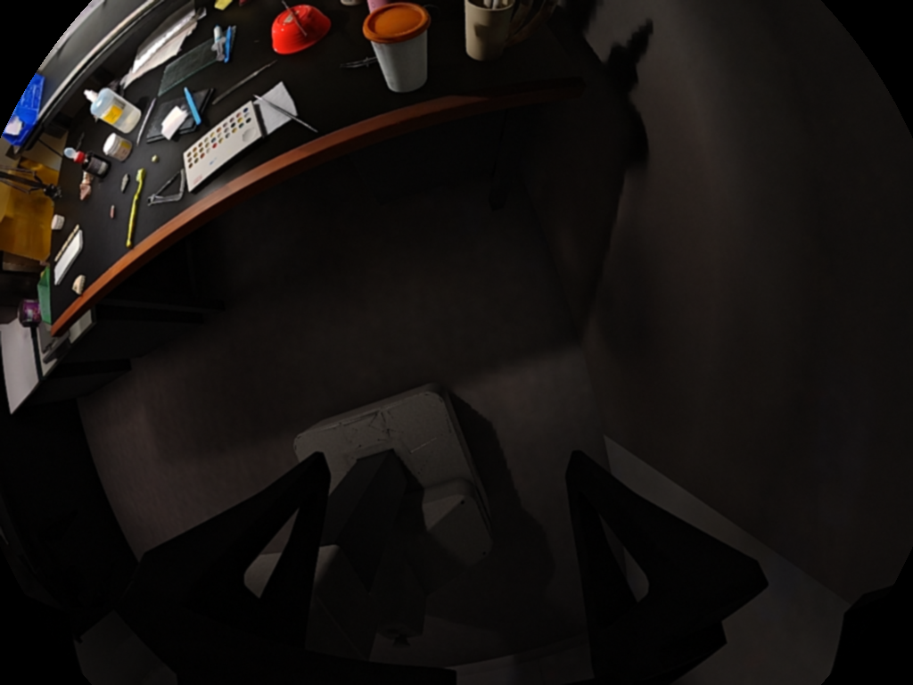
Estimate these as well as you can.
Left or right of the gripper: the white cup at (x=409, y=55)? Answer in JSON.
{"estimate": "left"}

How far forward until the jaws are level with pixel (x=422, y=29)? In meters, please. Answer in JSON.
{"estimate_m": 0.330}

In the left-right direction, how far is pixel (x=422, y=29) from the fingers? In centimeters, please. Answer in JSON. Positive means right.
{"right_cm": -3.5}

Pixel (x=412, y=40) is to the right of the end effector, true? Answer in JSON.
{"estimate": false}

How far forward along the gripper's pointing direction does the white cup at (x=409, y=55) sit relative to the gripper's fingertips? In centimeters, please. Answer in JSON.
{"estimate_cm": 36.3}

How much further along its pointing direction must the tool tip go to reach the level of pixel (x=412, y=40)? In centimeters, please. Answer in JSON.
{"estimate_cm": 33.9}

